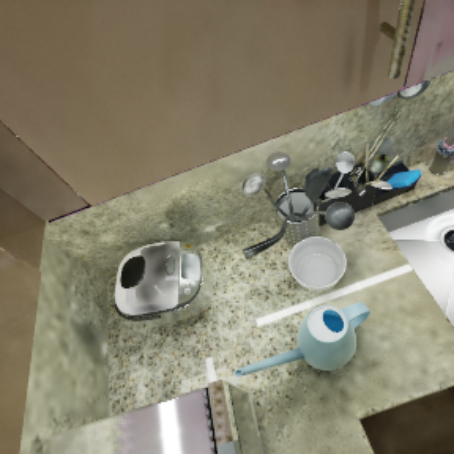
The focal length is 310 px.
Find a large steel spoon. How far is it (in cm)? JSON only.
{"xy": [275, 164], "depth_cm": 76.2}
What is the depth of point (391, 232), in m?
1.07
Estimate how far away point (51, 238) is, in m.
0.82
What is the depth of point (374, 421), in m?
1.38
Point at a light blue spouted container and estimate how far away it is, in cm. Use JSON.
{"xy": [323, 344], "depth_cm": 63.2}
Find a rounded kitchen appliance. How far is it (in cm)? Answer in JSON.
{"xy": [158, 292], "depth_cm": 74.7}
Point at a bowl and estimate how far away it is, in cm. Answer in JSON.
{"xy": [309, 257], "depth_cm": 91.7}
